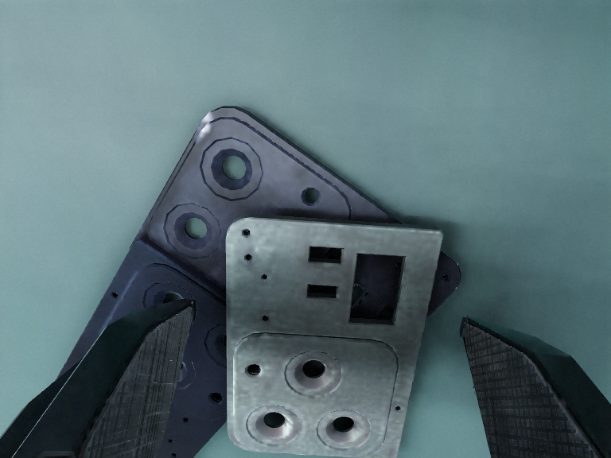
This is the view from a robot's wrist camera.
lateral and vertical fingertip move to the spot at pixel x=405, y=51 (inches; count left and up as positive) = -0.5, 2.2
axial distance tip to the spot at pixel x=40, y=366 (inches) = 0.8
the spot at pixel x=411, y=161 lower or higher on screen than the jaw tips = higher
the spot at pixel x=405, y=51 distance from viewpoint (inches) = 3.7
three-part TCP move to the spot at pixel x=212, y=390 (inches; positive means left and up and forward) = 1.4, -1.4, 0.3
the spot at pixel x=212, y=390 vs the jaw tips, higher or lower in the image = lower
